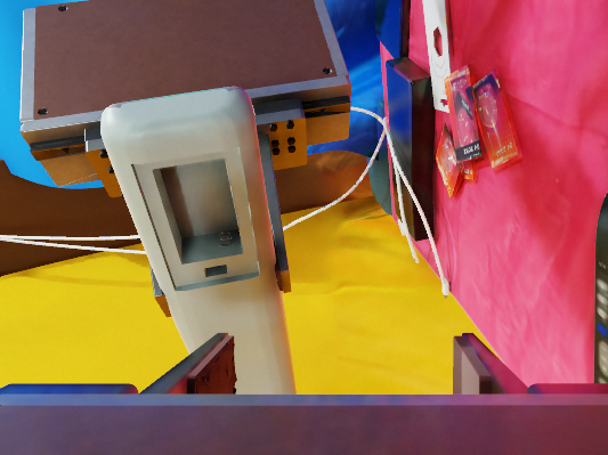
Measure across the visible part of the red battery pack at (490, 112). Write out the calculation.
Real span ~ 6.1 cm
Edges: (481, 78), (505, 161)
Span in pixels = sqrt((505 - 481)**2 + (161 - 78)**2) = 86 px
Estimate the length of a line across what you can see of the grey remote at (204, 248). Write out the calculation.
Real span ~ 4.7 cm
Edges: (148, 257), (272, 238)
Span in pixels = sqrt((272 - 148)**2 + (257 - 238)**2) = 125 px
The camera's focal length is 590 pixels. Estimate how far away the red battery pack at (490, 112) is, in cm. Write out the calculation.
Depth = focal length * real span / span in pixels = 590 * 6.1 / 86 = 41.8 cm
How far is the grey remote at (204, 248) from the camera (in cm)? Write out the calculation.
Depth = focal length * real span / span in pixels = 590 * 4.7 / 125 = 22.2 cm
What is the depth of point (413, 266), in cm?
68.9
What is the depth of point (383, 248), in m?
0.726
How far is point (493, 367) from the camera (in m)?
0.147
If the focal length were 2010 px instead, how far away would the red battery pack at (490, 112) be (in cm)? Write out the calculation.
Depth = focal length * real span / span in pixels = 2010 * 6.1 / 86 = 142.6 cm
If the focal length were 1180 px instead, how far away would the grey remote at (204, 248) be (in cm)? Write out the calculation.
Depth = focal length * real span / span in pixels = 1180 * 4.7 / 125 = 44.4 cm
